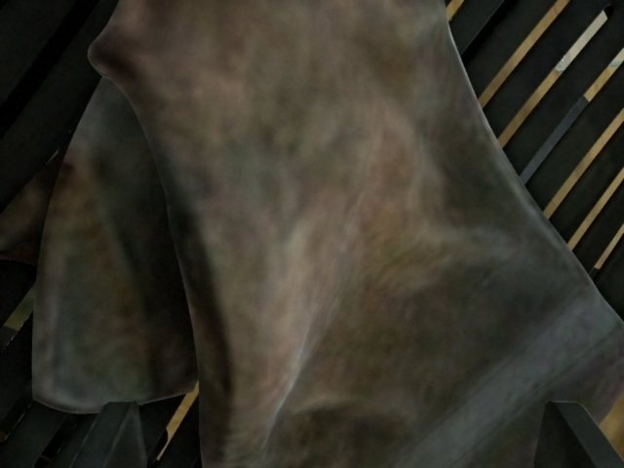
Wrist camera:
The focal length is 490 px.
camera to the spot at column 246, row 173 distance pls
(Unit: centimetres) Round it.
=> roughly 14 centimetres
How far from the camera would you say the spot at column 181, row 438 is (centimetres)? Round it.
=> roughly 26 centimetres
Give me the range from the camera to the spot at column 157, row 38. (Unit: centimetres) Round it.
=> roughly 14 centimetres
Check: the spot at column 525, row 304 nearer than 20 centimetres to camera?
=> no
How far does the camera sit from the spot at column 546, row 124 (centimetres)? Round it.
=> roughly 30 centimetres
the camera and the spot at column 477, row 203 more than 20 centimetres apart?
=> yes
